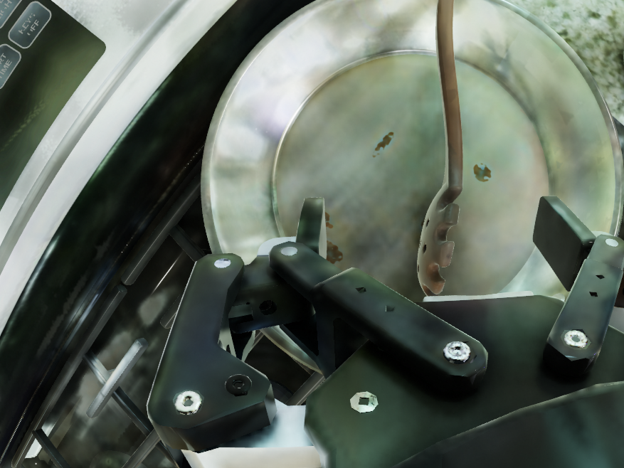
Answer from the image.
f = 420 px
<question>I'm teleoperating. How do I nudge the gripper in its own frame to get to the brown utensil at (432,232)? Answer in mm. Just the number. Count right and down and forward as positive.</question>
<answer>(11, 36, 42)</answer>
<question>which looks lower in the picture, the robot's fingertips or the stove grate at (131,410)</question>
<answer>The stove grate at (131,410)</answer>
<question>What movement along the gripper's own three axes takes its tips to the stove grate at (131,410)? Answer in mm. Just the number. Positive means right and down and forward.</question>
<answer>(-233, 224, 46)</answer>
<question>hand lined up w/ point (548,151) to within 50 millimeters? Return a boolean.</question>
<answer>False</answer>
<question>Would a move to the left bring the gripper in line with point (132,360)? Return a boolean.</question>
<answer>True</answer>
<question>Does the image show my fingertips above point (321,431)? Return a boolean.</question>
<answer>True</answer>
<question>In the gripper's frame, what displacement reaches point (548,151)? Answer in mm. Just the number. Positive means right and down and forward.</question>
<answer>(109, 12, 113)</answer>
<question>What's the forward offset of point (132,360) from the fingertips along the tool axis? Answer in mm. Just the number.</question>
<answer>65</answer>
